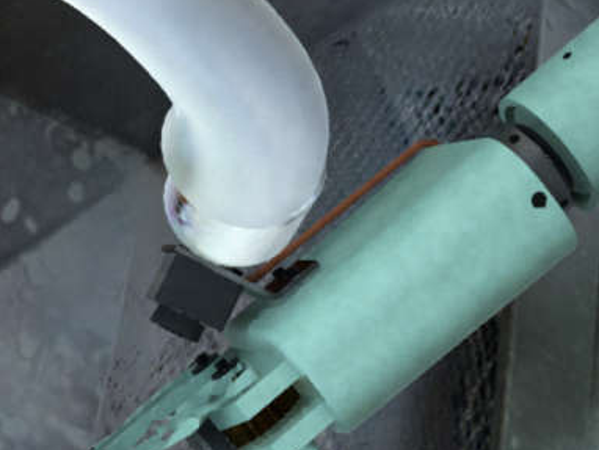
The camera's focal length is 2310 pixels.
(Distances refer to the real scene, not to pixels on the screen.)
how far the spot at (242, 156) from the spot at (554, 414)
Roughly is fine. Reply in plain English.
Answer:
53 cm
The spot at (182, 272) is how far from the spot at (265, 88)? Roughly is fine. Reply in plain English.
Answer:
~41 cm
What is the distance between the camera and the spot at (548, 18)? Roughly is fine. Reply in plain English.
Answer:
The depth is 90 cm.
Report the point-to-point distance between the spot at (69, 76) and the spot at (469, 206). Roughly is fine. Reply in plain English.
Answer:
About 44 cm, straight-line.
